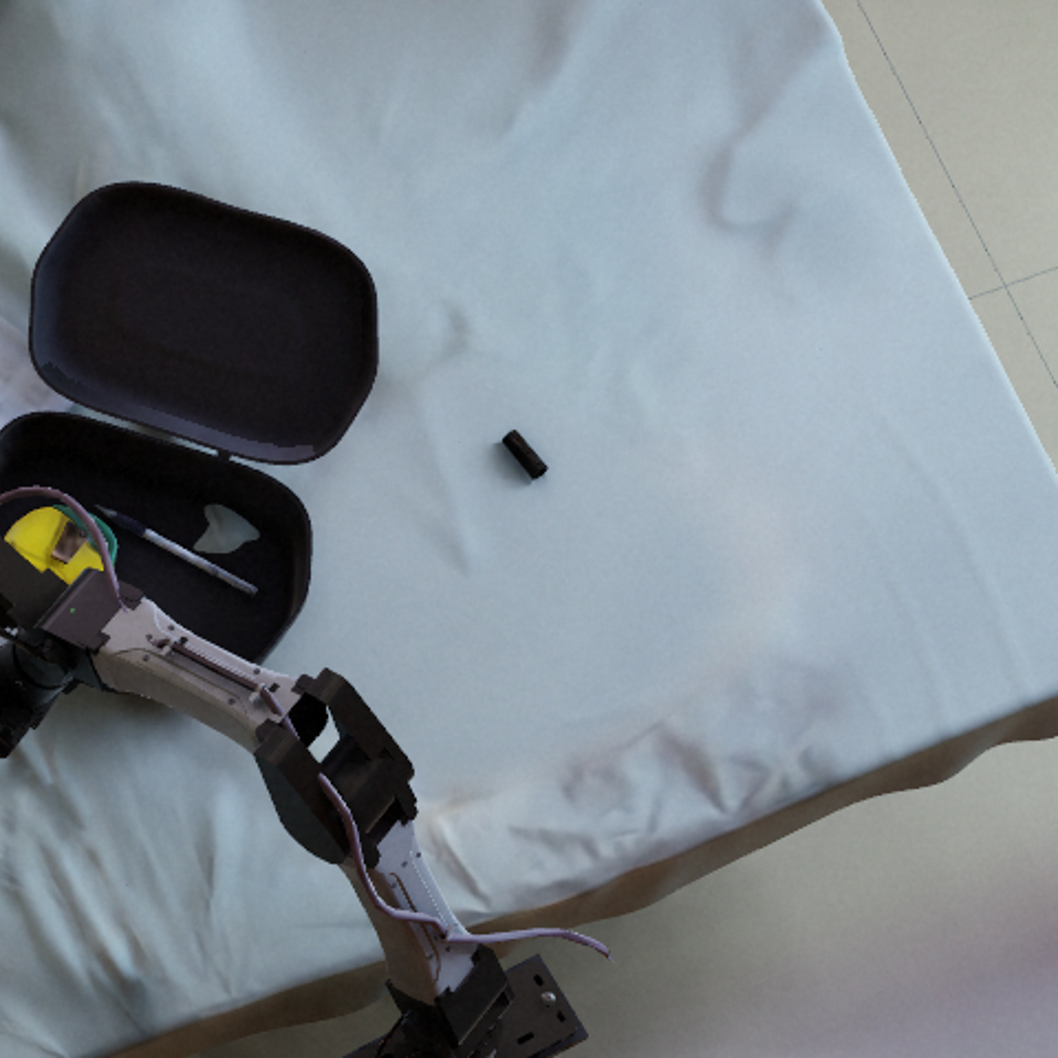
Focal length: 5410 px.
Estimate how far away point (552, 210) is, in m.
4.734
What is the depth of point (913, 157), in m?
5.344
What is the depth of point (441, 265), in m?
4.703
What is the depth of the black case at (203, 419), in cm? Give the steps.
Physical span: about 25.4 cm
Opposite edges: (31, 362), (318, 458)
Span in pixels = sqrt((318 - 31)^2 + (458 - 362)^2) = 303 px
Depth = focal length * physical span / span in pixels = 5410 * 25.4 / 303 = 453.5 cm
